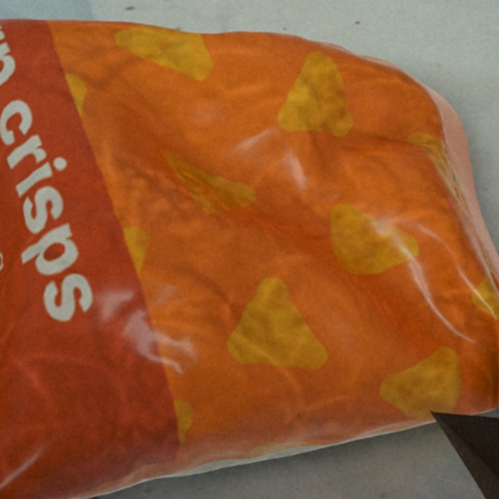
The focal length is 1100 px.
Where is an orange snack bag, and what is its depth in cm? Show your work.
Pixel: (247, 207)
Edge pixels: (149, 24), (207, 471)
Size in the image = sqrt((207 - 149)^2 + (471 - 24)^2) = 451 px
Real size: about 9.1 cm
Depth = focal length * real size / size in the image = 1100 * 9.1 / 451 = 22.2 cm
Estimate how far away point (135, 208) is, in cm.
20.4
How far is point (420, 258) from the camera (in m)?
0.226
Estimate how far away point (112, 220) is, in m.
0.202
